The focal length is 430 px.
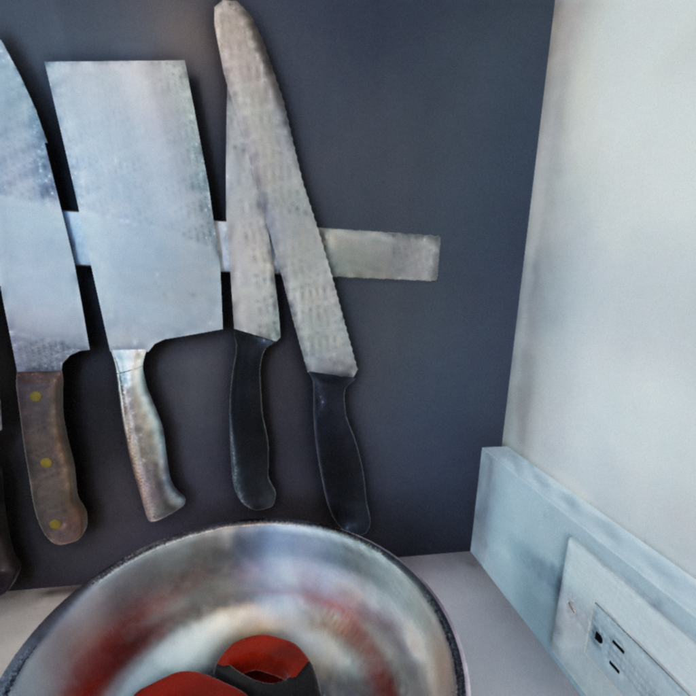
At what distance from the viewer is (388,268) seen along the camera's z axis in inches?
12.69

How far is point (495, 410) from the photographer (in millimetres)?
372

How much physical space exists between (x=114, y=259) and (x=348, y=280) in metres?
0.157

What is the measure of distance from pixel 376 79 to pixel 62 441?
326 millimetres

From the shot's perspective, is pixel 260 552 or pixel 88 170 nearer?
pixel 88 170

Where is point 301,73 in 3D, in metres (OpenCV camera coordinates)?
(-0.032, -0.186, 0.294)

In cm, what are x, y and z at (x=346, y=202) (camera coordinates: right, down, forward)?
(-0.1, -10.6, 31.6)

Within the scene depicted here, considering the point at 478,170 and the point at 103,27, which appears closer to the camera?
the point at 103,27

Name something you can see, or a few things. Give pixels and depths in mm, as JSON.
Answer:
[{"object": "large knife", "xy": [32, 206], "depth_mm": 262}, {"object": "slim knife", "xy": [321, 324], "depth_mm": 313}, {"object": "carving knife", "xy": [257, 251], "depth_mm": 296}, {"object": "cleaver", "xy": [104, 117], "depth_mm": 261}]

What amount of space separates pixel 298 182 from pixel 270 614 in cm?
28.7

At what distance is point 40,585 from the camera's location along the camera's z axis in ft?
1.062

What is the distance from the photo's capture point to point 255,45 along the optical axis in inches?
10.69

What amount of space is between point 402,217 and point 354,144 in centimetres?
6.2

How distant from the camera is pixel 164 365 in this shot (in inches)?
12.28

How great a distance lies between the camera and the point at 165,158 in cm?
27.2

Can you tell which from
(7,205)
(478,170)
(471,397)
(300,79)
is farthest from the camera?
(471,397)

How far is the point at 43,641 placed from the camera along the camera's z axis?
7.76 inches

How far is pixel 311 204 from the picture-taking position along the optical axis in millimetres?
312
